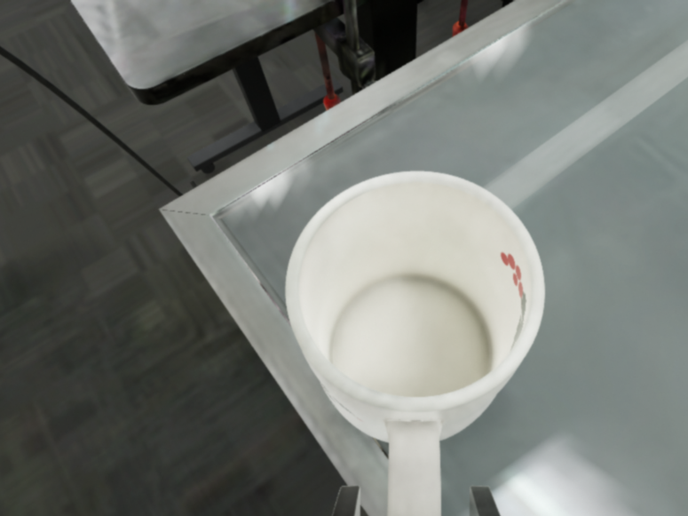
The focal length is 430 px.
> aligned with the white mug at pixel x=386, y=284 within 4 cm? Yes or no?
no
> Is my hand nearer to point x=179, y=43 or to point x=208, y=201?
point x=208, y=201
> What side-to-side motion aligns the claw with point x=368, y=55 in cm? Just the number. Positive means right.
-3.5
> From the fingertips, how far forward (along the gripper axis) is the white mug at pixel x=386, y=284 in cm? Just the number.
9.4
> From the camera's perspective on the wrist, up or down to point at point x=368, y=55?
up
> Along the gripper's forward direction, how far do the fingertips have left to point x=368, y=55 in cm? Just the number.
27.0
